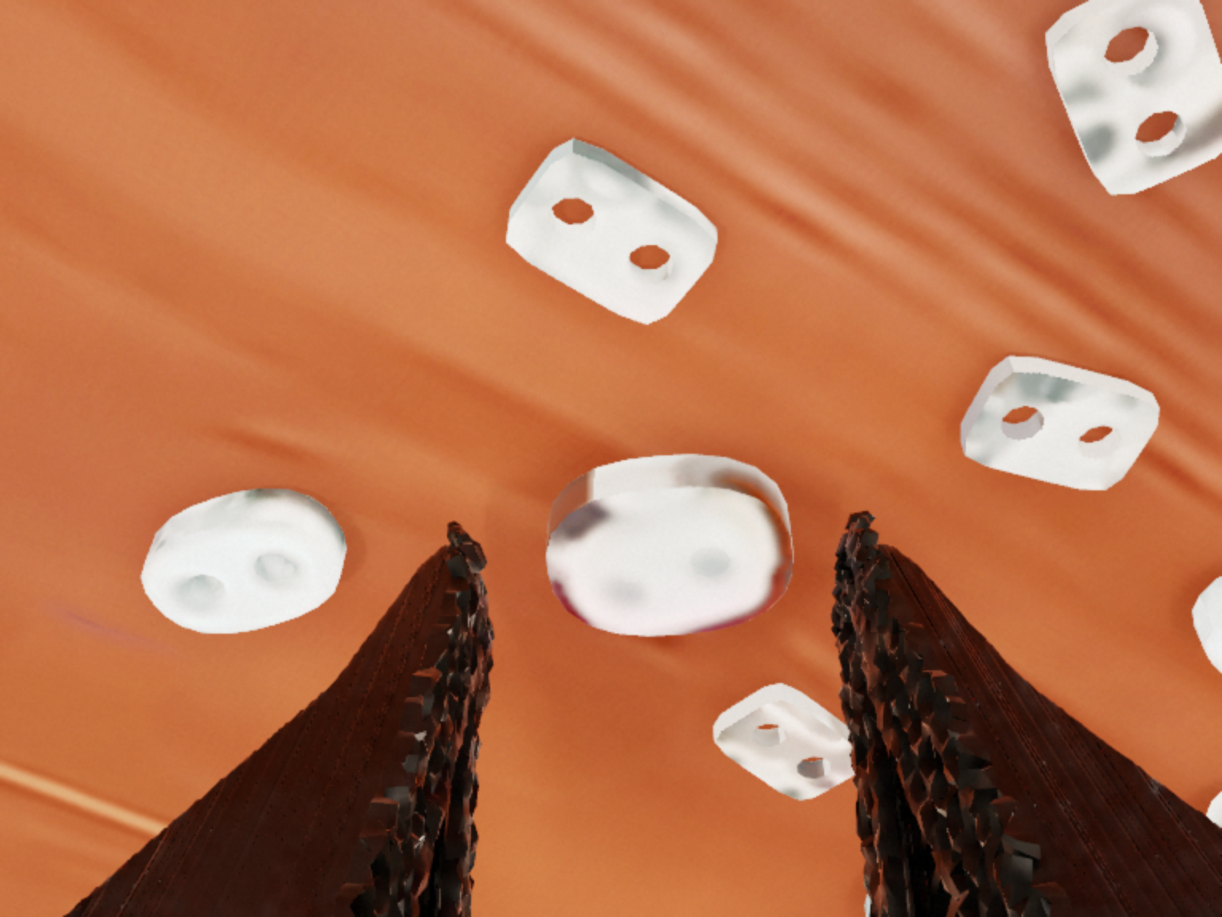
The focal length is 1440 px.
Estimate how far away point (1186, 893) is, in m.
0.09
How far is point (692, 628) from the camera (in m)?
0.16
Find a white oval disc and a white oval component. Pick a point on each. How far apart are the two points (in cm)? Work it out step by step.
White oval disc: at (193, 573), depth ≈ 15.6 cm
White oval component: at (611, 537), depth ≈ 15.2 cm
Difference across the image ≈ 4.6 cm
Depth difference = 15.6 − 15.2 = 0.4 cm
Distance = √(difference across the image² + depth difference²) = √(4.6² + 0.4²) = 4.6 cm
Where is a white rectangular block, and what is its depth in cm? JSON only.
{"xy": [1122, 161], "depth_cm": 12.6}
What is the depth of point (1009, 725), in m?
0.11
